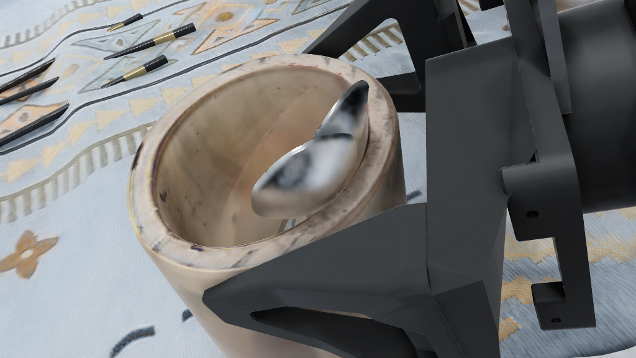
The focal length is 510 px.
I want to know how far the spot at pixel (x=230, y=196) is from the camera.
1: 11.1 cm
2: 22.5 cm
2
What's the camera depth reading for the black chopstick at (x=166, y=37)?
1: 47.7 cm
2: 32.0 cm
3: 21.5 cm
1
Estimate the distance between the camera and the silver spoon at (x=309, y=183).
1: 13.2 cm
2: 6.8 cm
1
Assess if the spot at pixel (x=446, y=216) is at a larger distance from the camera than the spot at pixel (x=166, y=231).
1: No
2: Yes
1
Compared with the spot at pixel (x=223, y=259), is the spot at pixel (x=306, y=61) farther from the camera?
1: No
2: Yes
2
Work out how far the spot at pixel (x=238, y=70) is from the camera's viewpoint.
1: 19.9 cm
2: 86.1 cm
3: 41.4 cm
1
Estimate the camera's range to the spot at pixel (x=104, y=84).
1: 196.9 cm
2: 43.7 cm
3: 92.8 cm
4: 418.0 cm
2
